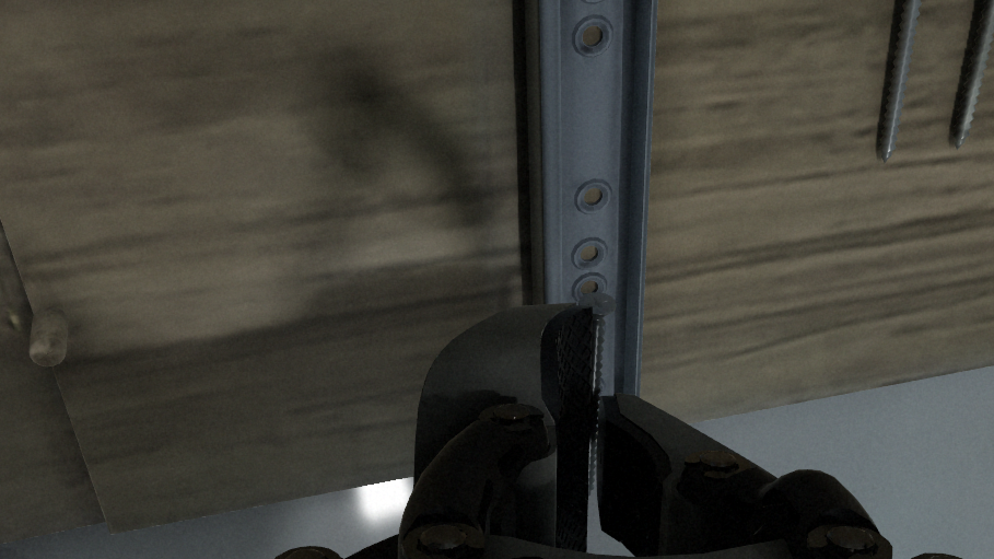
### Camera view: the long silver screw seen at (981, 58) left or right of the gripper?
right

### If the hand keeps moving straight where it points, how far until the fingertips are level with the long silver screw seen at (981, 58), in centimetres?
3.0

